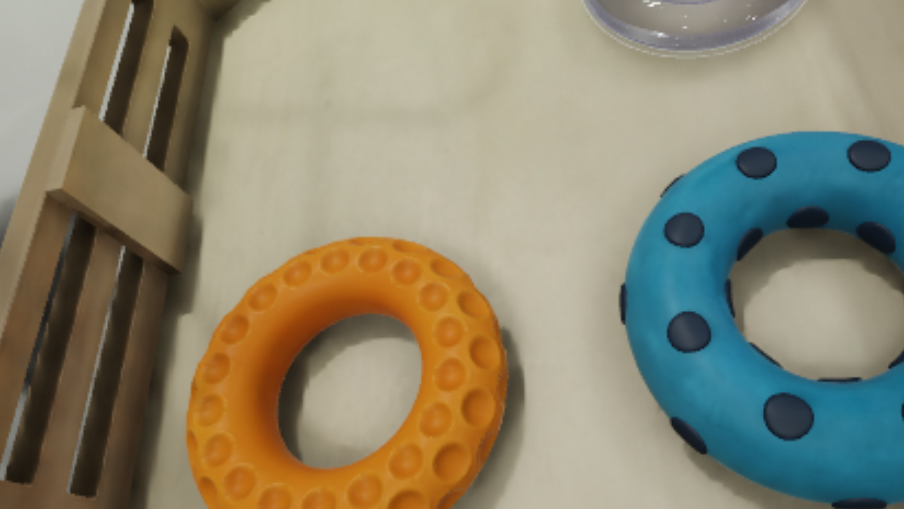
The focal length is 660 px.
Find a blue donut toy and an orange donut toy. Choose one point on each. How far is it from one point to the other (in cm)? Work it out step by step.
Blue donut toy: pixel (808, 435), depth ≈ 13.8 cm
Orange donut toy: pixel (240, 446), depth ≈ 16.5 cm
Gap across the image ≈ 13.1 cm
Depth gap = 16.5 − 13.8 = 2.7 cm
Total distance = √(gap across the image² + depth gap²) = √(13.1² + 2.7²) = 13.4 cm
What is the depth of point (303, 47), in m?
0.27
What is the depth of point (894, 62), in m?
0.21
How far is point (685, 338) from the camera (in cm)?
15.2
